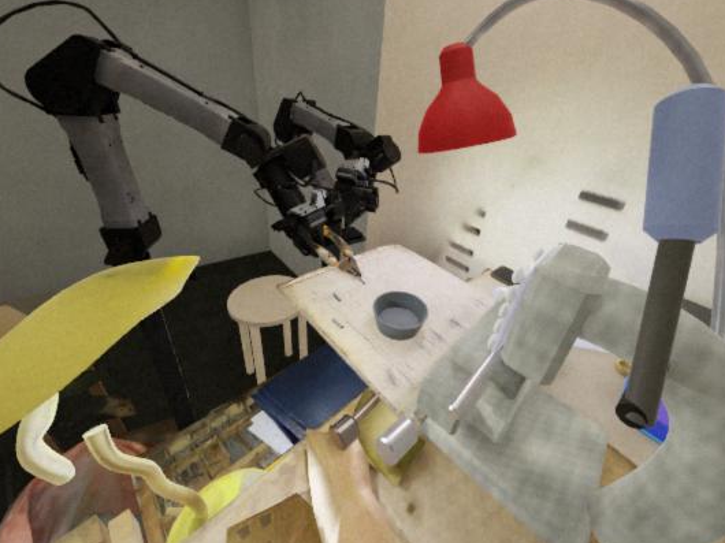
What gripper opening do I need for the dark grey bowl seen at (400, 308) (m)? Answer: around 0.089 m
Range to the dark grey bowl seen at (400, 308) (m)? Answer: around 0.519 m
